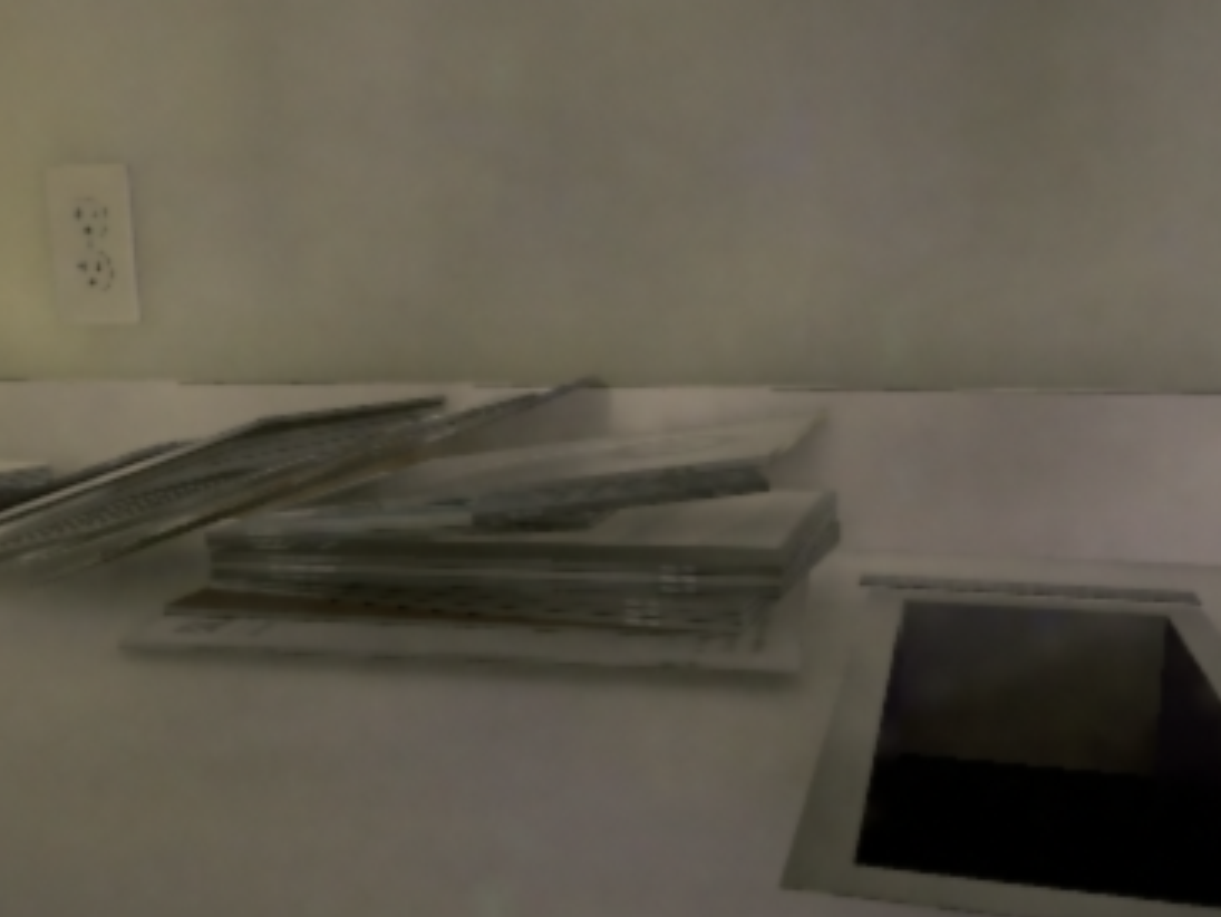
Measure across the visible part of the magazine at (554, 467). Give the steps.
Real size ≈ 28.4 cm
Edge pixels: (304, 499), (805, 436)
Apparent size = √((805 − 304)² + (499 − 436)²) = 505 px
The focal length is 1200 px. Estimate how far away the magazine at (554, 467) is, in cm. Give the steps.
Distance from the camera = focal length × real size ÷ apparent size = 1200 × 28.4 ÷ 505 = 67.5 cm
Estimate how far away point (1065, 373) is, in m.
0.733
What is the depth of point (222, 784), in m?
0.403
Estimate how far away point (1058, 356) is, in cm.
73.2
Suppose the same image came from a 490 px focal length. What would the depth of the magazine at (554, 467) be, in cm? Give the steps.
Distance from the camera = focal length × real size ÷ apparent size = 490 × 28.4 ÷ 505 = 27.6 cm
